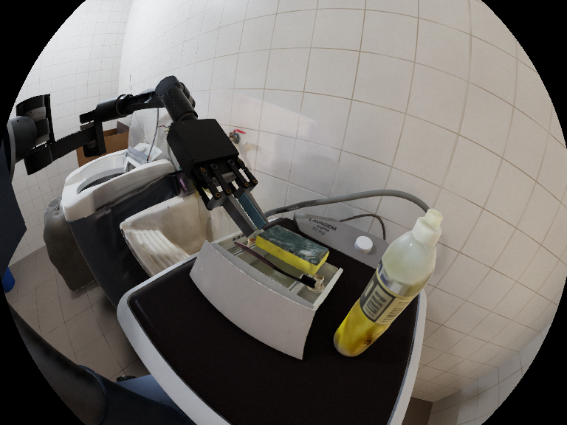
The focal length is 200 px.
The grey drain hose at (376,192) closer than 20 centimeters to the lens? True or false?
Answer: false
The washing machine at (142,347) closer than 9.5 centimeters to the lens? True or false?
Answer: false
The point at (351,381) closer than 40 centimeters to the lens? True or false?
Answer: true
The yellow detergent bottle at (390,294) closer than 10 centimeters to the lens? True or false?
Answer: false
The point at (131,190) closer than 30 centimeters to the lens? True or false?
Answer: false
The point at (349,244) closer than 100 centimeters to the lens? True or false?
Answer: true
Please report the distance between the lens and the point at (274,372). In centimetres, please.
Answer: 21.0
what depth is the point at (110,237) at
In centimetres, please.
Answer: 68.5
